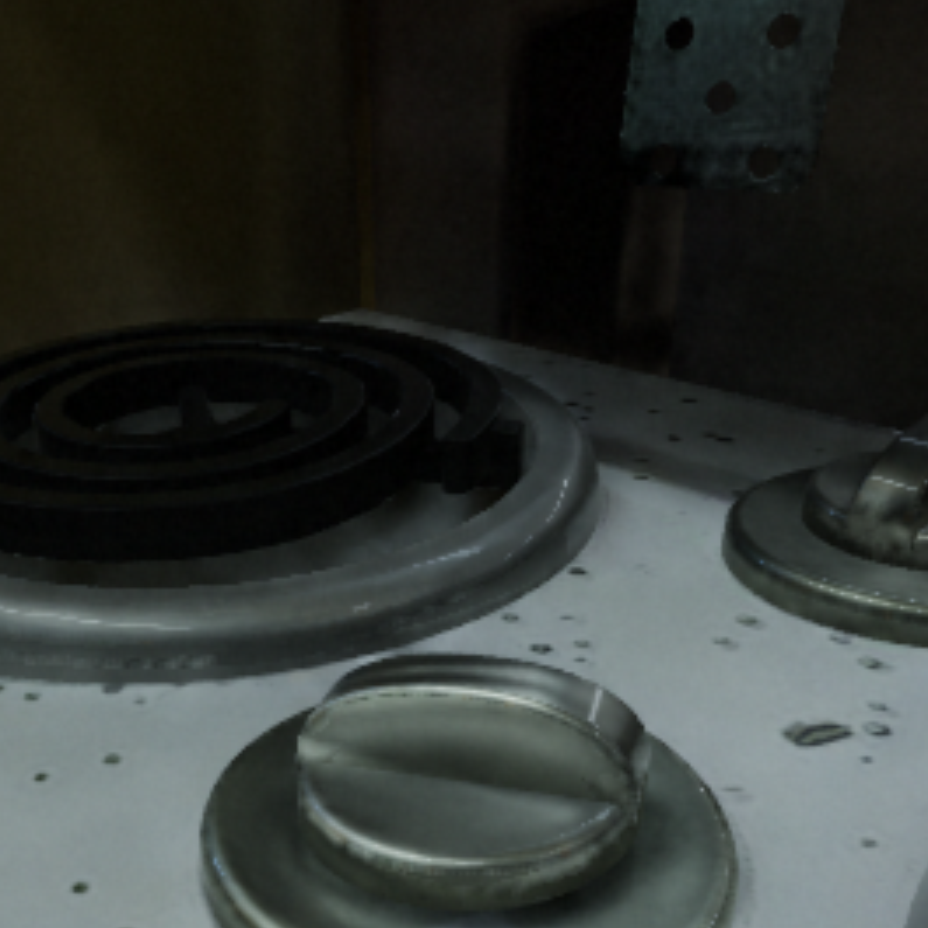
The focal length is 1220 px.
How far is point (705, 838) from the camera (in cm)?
11.9
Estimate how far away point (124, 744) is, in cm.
14.6
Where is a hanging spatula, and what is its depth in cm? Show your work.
Location: (800, 82)
Edge pixels: (630, 58), (829, 82)
Size in pixels = √((829 - 630)² + (82 - 58)²) = 200 px
True size ≈ 2.7 cm
Distance from the camera = focal length · true size / size in pixels = 1220 · 2.7 / 200 = 16.5 cm
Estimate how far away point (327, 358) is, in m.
0.23
